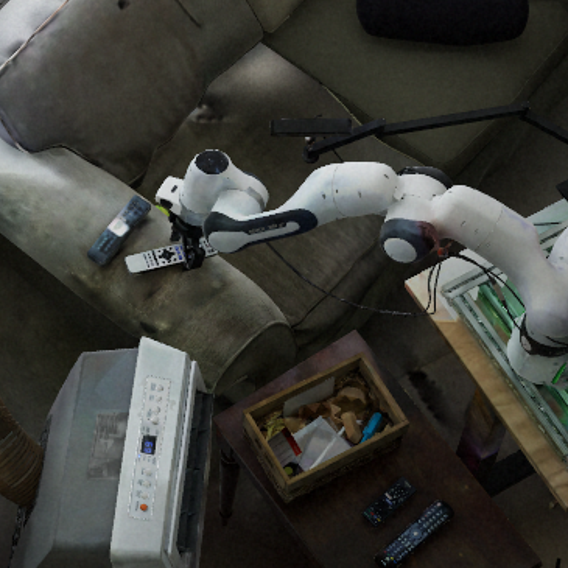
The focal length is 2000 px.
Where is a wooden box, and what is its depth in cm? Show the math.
Location: (340, 466)
Endpoints: (258, 460), (390, 394)
Span in pixels = √((390 - 258)² + (460 - 394)²) = 148 px
Real span ≈ 31.5 cm
Distance = focal length × real span / span in pixels = 2000 × 31.5 / 148 = 425.7 cm
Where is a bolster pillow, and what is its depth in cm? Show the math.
Location: (494, 8)
Endpoints: (356, 0), (528, 10)
Span in pixels = √((528 - 356)² + (10 - 0)²) = 172 px
Real span ≈ 42.6 cm
Distance = focal length × real span / span in pixels = 2000 × 42.6 / 172 = 495.3 cm
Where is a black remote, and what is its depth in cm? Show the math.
Location: (394, 497)
Endpoints: (368, 521), (410, 482)
Span in pixels = √((410 - 368)² + (521 - 482)²) = 57 px
Real span ≈ 12.9 cm
Distance = focal length × real span / span in pixels = 2000 × 12.9 / 57 = 452.6 cm
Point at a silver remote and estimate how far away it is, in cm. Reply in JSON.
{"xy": [137, 263], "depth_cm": 436.1}
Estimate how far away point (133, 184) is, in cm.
474.6
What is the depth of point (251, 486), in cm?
490.1
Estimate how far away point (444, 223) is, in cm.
391.4
